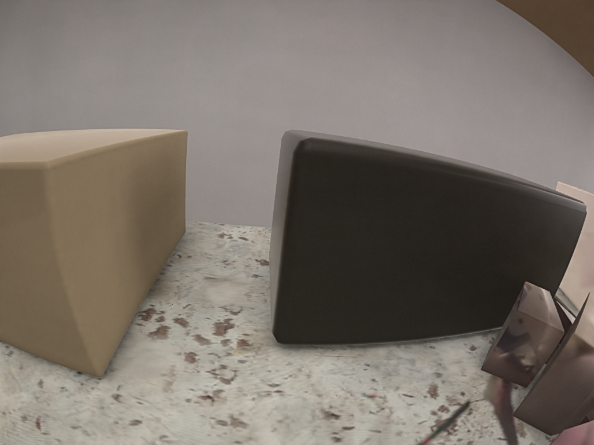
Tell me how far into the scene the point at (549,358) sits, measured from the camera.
roughly 5.5 inches
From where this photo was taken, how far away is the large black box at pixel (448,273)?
roughly 5.9 inches
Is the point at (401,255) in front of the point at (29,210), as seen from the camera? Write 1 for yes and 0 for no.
0
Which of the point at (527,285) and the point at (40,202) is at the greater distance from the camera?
the point at (527,285)
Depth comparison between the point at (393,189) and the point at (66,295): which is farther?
the point at (393,189)
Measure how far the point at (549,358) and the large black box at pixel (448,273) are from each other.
roughly 5.0 inches
